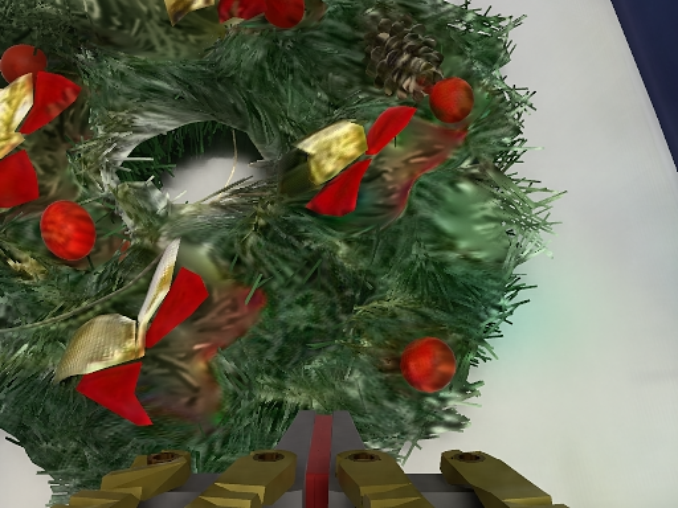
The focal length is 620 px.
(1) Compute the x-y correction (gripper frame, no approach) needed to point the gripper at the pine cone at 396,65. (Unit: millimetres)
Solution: Move the gripper 34 mm to the right and 158 mm up.
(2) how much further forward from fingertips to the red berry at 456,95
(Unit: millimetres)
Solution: About 128 mm.
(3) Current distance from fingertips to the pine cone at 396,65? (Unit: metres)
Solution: Roughly 0.208 m.
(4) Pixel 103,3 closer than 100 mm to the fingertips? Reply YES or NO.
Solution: NO
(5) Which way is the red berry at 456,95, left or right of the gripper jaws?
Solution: Confirmed: right.
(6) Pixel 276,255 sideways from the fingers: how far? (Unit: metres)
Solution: Looks like 0.025 m to the left.
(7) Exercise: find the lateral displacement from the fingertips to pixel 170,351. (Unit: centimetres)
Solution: From here, 7.0 cm to the left.
